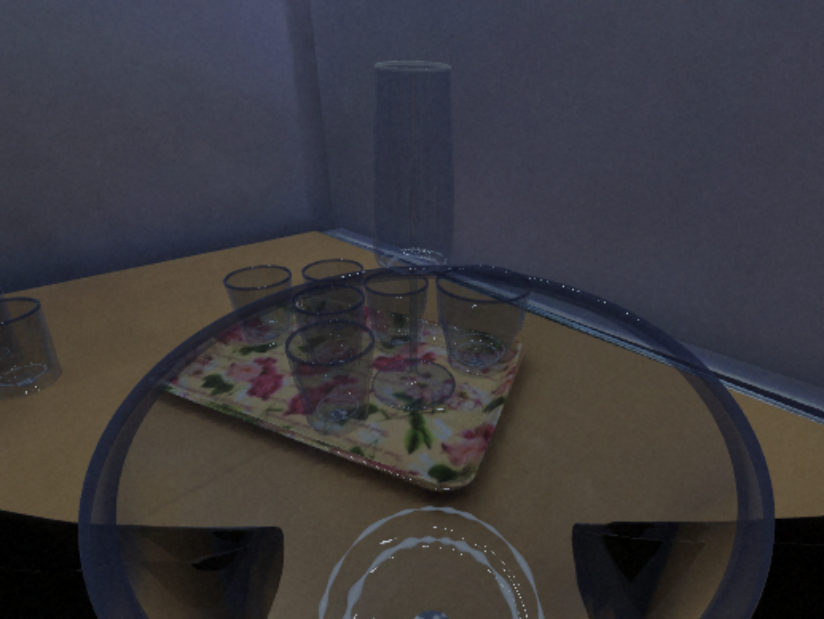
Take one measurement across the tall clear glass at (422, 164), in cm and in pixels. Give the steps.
True span ~ 5.4 cm
Edge pixels: (371, 164), (453, 164)
Apparent span = 453 - 371 = 82 px
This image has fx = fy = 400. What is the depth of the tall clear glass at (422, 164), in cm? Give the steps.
Distance from the camera = focal length * true span / apparent span = 400 * 5.4 / 82 = 26.3 cm
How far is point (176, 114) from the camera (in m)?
0.65
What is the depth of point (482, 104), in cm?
53.9
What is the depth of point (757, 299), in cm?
39.1
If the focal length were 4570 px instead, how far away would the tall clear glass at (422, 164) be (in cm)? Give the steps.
Distance from the camera = focal length * true span / apparent span = 4570 * 5.4 / 82 = 301.0 cm
